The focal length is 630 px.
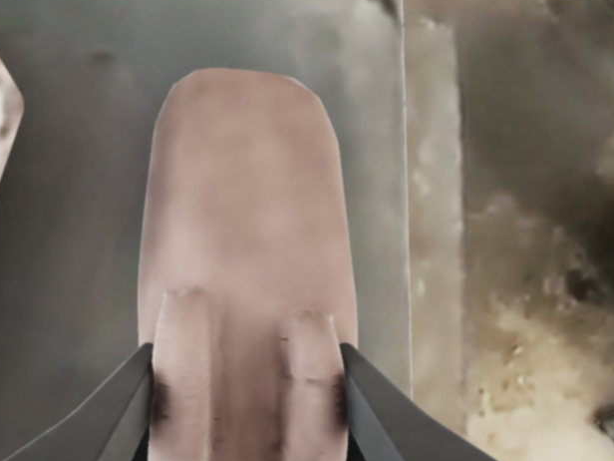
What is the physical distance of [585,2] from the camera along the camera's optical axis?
41.3 centimetres

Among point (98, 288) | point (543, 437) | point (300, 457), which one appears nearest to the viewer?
point (300, 457)

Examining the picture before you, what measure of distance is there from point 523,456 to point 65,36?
0.35 m

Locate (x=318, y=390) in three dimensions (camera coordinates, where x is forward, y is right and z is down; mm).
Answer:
(103, 2, 26)

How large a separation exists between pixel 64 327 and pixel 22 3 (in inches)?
4.11

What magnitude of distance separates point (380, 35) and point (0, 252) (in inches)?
5.48

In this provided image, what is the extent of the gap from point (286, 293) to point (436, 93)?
31.2cm

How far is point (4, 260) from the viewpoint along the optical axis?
192 millimetres

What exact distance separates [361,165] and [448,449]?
13.5 cm

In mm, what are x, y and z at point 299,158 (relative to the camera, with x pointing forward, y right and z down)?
(124, -2, -14)

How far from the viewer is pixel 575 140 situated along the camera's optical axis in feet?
1.34

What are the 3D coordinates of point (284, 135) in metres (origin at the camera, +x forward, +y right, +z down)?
(0.125, -0.005, -0.019)

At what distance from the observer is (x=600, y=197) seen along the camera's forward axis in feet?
1.34

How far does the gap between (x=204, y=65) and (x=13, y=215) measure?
77 millimetres

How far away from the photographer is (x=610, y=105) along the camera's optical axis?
411mm

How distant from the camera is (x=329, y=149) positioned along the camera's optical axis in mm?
131

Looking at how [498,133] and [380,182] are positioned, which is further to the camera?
[498,133]

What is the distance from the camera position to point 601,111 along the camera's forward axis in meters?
0.41

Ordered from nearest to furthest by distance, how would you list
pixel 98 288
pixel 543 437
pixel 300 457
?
1. pixel 300 457
2. pixel 98 288
3. pixel 543 437

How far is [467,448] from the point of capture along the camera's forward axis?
0.259 ft

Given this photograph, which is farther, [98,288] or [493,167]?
[493,167]

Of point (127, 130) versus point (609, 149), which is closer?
point (127, 130)

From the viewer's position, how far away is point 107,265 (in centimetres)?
19.5
